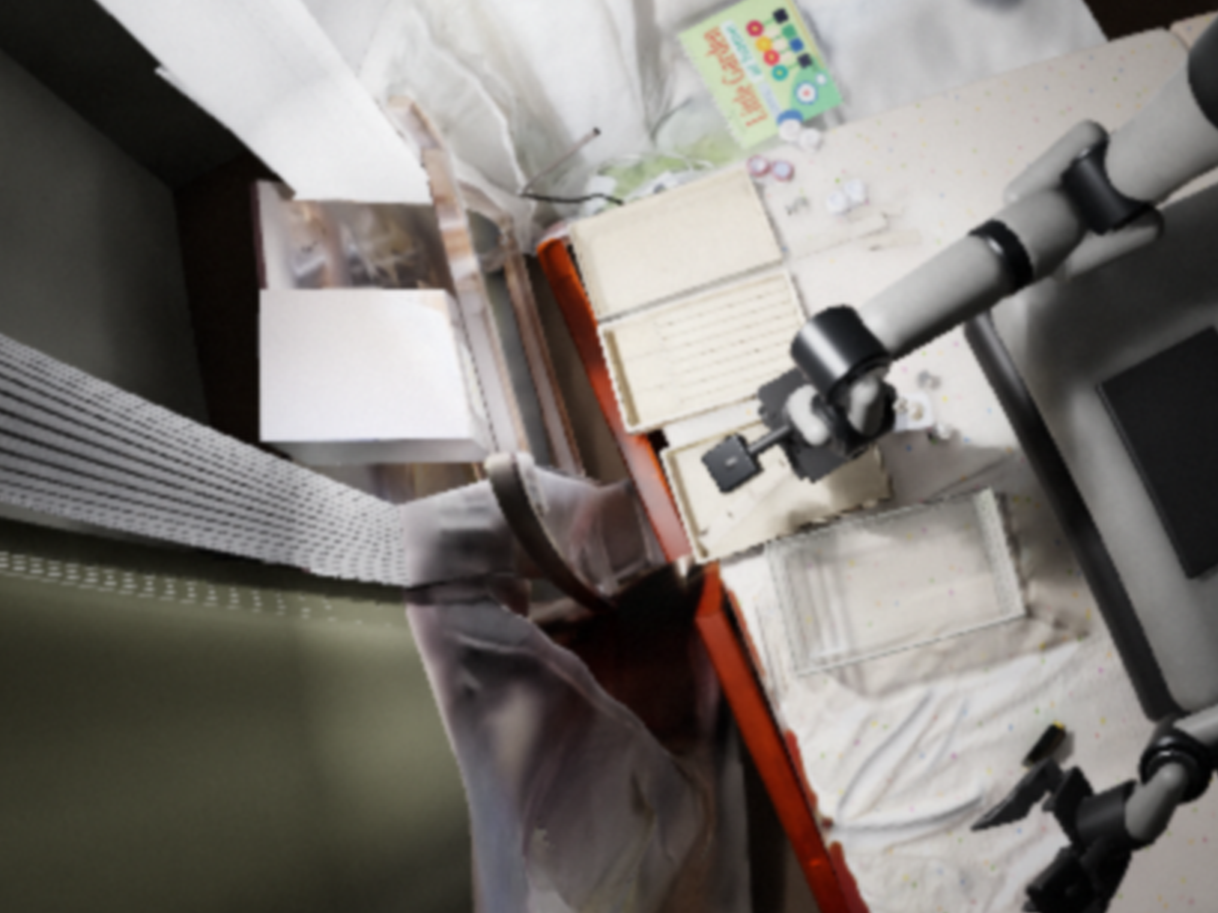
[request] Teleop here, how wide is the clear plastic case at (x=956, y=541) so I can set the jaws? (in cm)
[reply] 13.4 centimetres
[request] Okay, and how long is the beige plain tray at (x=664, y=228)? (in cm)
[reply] 22.5 centimetres
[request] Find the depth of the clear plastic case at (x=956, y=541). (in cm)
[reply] 87.8 centimetres
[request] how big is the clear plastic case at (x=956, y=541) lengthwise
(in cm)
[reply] 24.2 centimetres
